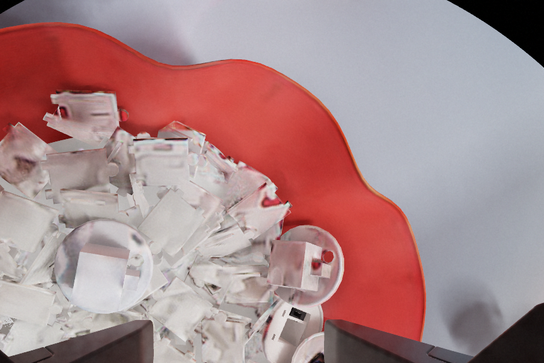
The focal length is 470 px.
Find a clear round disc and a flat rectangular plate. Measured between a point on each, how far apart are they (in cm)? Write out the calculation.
Clear round disc: pixel (79, 272), depth ≈ 14.7 cm
Flat rectangular plate: pixel (75, 176), depth ≈ 15.5 cm
Offset across the image ≈ 3.0 cm
Depth offset = 15.5 - 14.7 = 0.8 cm
Straight-line distance = √(offset across the image² + depth offset²) = √(3.0² + 0.8²) = 3.1 cm
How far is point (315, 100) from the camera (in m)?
0.158
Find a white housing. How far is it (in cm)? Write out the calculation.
Pixel: (312, 276)
Edge pixels: (299, 307), (312, 226)
Apparent size = √((312 - 299)² + (307 - 226)²) = 82 px
Real size ≈ 3.3 cm
Depth = focal length × real size / apparent size = 470 × 3.3 / 82 = 18.9 cm
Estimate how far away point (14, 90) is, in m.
0.148
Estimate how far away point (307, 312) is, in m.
0.201
